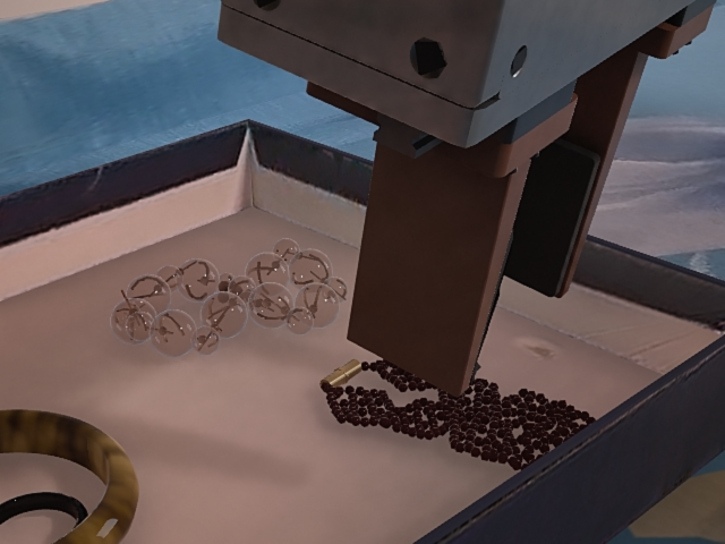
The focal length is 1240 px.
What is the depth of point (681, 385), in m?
0.254
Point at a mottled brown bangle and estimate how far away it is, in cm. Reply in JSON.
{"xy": [13, 422], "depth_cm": 27.5}
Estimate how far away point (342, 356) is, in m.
0.320
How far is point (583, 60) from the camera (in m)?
0.190
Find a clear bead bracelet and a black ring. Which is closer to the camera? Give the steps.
Clear bead bracelet: pixel (309, 303), depth ~ 32.4 cm
Black ring: pixel (44, 501), depth ~ 25.9 cm
Depths: 25.9 < 32.4
Answer: black ring
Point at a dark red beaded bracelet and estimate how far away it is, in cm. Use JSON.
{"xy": [478, 414], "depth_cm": 28.6}
